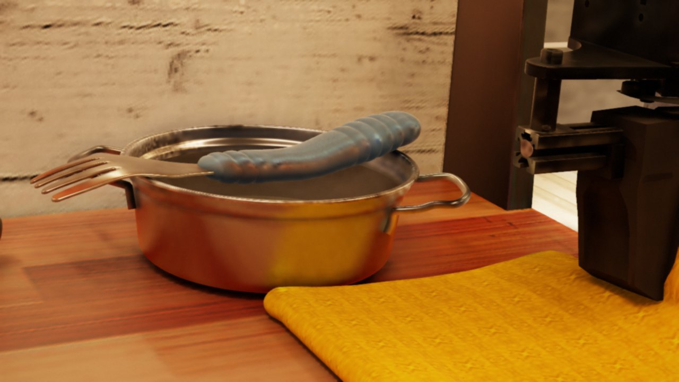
Give the depth of the blue handled fork at (x=362, y=142) relative to the camera. Answer: 38.3 cm
Depth check: which is nearer the camera, the point at (x=180, y=136) or the point at (x=666, y=317)? Answer: The point at (x=666, y=317)
Distance of the point at (x=357, y=256) from the lens? Answer: 35.3 cm
Is the point at (x=425, y=235) less than 100 cm away from where the picture was taken? Answer: Yes
Using depth, how far is the blue handled fork at (x=362, y=142) from the point at (x=357, y=256)? Answer: 4.7 cm
How far from the point at (x=425, y=235) is the point at (x=391, y=314)? Answer: 9.0 cm
